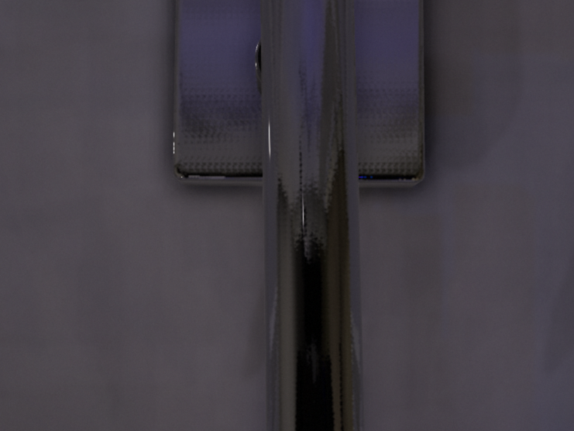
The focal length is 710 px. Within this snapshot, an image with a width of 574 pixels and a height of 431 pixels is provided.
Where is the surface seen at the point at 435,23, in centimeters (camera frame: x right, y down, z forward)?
(4.0, -5.2, 19.4)

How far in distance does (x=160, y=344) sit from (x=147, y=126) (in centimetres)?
5.8

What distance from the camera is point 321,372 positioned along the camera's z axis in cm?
12.0

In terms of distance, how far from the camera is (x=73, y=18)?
191 mm

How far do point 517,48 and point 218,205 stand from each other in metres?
0.092

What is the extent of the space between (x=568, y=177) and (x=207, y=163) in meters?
0.096

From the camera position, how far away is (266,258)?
0.127 metres

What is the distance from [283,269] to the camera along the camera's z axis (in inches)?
4.84

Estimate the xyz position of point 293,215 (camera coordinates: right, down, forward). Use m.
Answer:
(0.001, 0.000, 0.123)

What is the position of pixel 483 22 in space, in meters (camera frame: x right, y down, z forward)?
(0.054, -0.053, 0.194)

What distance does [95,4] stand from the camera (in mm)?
192

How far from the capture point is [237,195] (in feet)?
0.619

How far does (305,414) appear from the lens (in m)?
0.119

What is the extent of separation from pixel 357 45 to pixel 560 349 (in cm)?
9.6

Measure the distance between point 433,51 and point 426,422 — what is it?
0.099 meters

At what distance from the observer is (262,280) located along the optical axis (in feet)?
0.615

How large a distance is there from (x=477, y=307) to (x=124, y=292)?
93mm

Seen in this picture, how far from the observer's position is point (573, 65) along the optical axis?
7.62 inches
